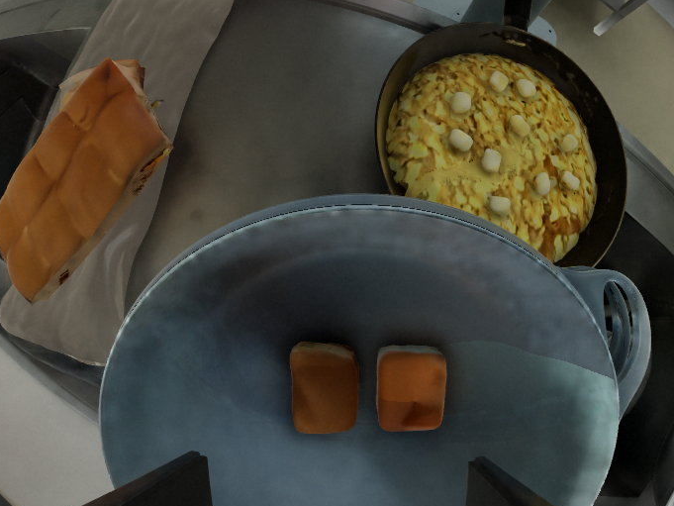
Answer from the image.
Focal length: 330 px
| fingertips to the black frying pan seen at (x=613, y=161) | 11 inches right / 9 inches up / 5 inches forward. |
| offset from gripper axis to the bread roll seen at (x=403, y=369) | 2 inches right / 1 inch up. |
| the point at (x=48, y=413) distance (gripper tips) | 16 inches. |
| shift to point the gripper at the point at (x=194, y=348) | 4 inches left / 2 inches up. |
| end effector to the bread roll seen at (x=403, y=369) axial | 7 inches. |
| fingertips to the point at (x=194, y=348) along approach axis | 5 inches. |
